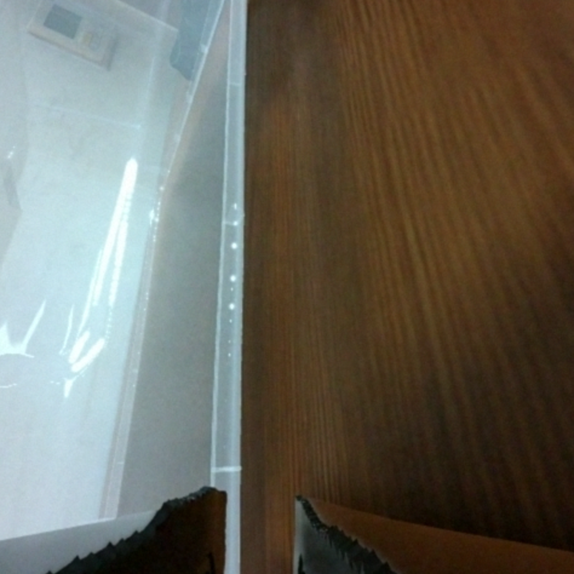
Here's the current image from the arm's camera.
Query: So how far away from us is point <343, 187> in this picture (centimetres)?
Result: ~9.2 centimetres
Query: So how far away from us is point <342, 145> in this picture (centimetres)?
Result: ~9.7 centimetres
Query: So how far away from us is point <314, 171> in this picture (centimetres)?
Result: ~10.8 centimetres
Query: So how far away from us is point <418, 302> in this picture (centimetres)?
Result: ~6.3 centimetres
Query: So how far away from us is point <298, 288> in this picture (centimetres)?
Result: ~10.2 centimetres
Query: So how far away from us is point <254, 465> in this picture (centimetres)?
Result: ~10.2 centimetres
